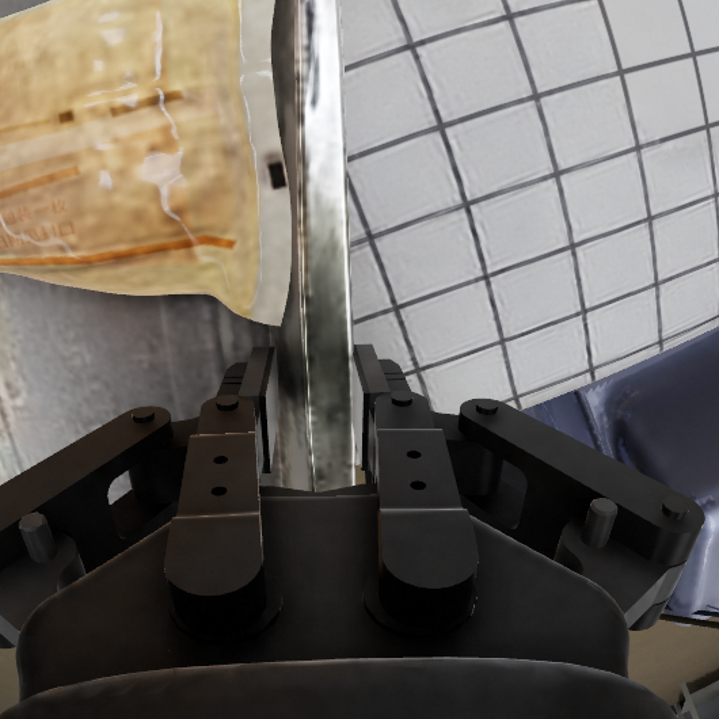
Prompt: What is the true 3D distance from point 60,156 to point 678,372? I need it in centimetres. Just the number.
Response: 52.7

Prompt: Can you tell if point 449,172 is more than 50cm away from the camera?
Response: no

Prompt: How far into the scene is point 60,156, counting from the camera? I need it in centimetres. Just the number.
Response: 10.1

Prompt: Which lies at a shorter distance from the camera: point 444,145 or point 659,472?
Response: point 444,145

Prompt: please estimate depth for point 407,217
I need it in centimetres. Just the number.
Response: 23.3

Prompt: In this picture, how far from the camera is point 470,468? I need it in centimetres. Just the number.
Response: 11.2

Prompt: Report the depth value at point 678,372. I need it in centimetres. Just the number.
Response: 45.3

